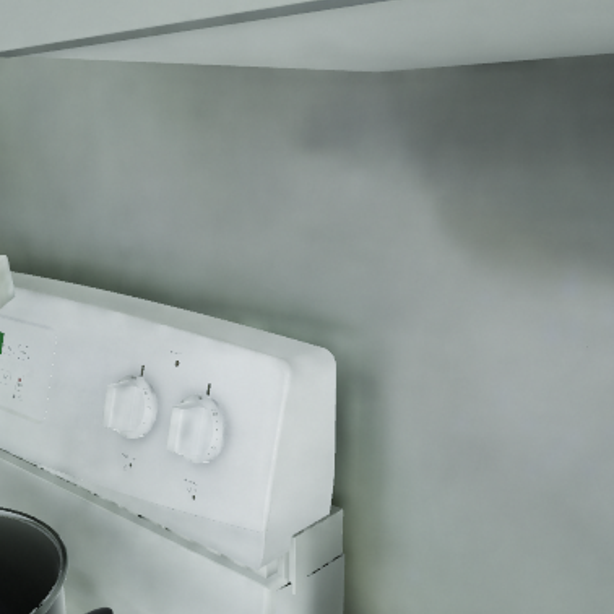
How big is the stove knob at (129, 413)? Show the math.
Actual size ≈ 5.0 cm
Edges: (126, 436), (135, 375)
Size in the image = √((135 - 126)² + (436 - 375)²) = 62 px
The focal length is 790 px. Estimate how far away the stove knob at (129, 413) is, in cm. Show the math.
Distance from the camera = focal length · actual size / size in the image = 790 · 5.0 / 62 = 63.7 cm
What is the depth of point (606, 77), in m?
0.449
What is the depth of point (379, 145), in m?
0.559
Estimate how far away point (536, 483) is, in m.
0.537
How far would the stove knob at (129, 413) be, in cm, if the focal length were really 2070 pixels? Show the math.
Distance from the camera = focal length · actual size / size in the image = 2070 · 5.0 / 62 = 166.9 cm
